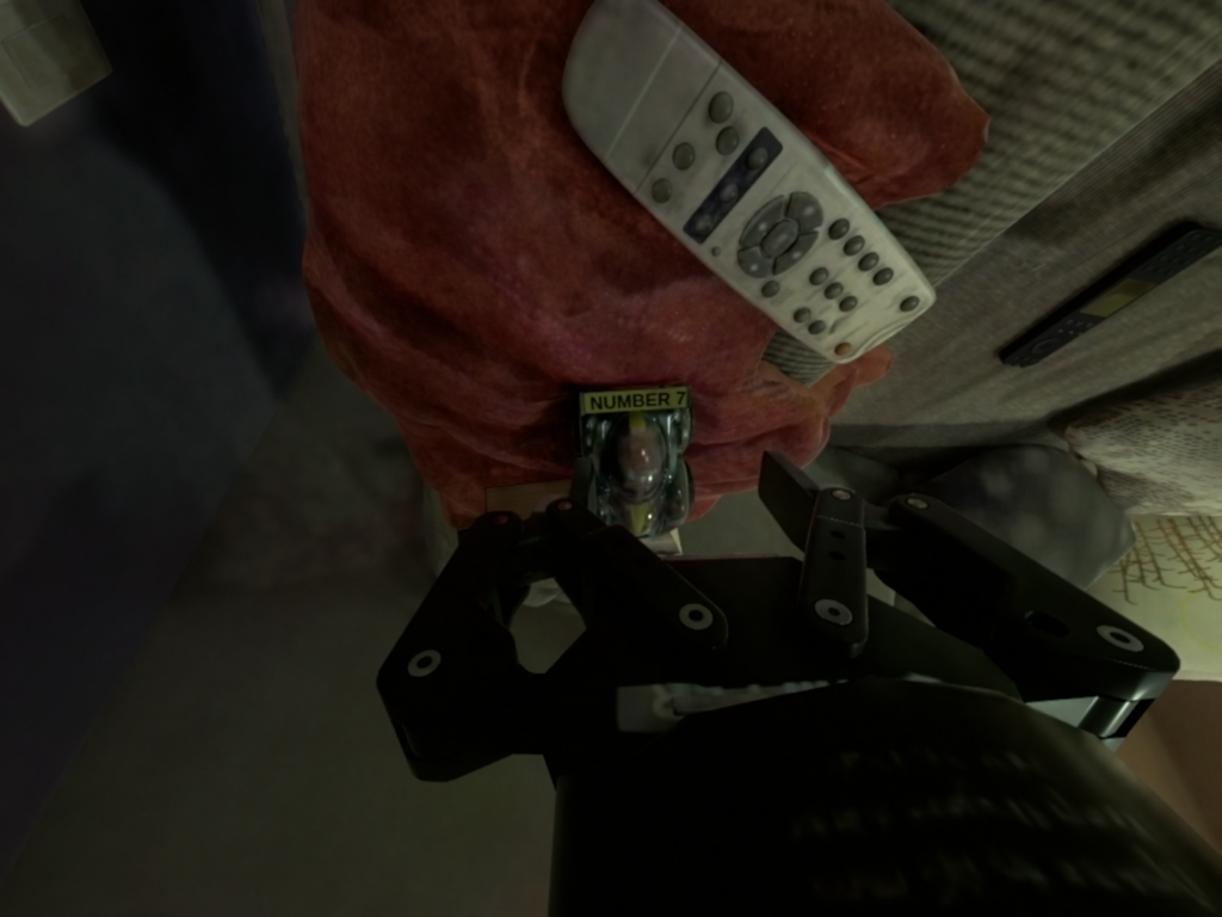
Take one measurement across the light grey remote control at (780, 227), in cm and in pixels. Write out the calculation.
Actual size ≈ 15.9 cm
Edge pixels: (579, 26), (890, 337)
Size in the image = √((890 − 579)² + (337 − 26)²) = 440 px
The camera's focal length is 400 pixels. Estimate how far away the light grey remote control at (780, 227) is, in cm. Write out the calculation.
Depth = focal length × actual size / size in the image = 400 × 15.9 / 440 = 14.5 cm
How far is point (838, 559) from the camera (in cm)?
8.8
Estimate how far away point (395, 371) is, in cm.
20.6
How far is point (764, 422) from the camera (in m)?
0.224
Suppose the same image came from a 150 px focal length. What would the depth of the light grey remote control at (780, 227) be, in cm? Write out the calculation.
Depth = focal length × actual size / size in the image = 150 × 15.9 / 440 = 5.4 cm
